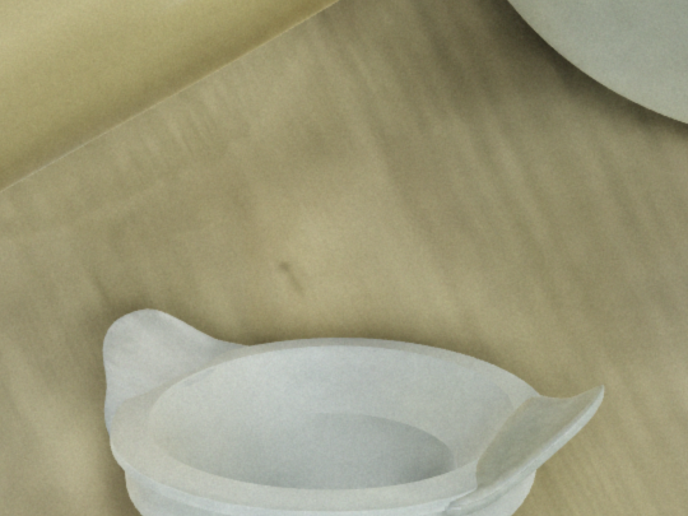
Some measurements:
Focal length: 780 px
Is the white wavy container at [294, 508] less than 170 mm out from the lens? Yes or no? yes
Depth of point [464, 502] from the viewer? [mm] Looks like 105 mm.
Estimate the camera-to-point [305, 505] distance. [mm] Maybe 104 mm.
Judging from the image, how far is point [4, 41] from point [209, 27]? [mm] It comes to 24 mm.
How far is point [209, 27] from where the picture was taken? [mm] Point [209, 27] sits about 97 mm away.
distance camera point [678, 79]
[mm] 144 mm.
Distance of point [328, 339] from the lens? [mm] Roughly 173 mm.
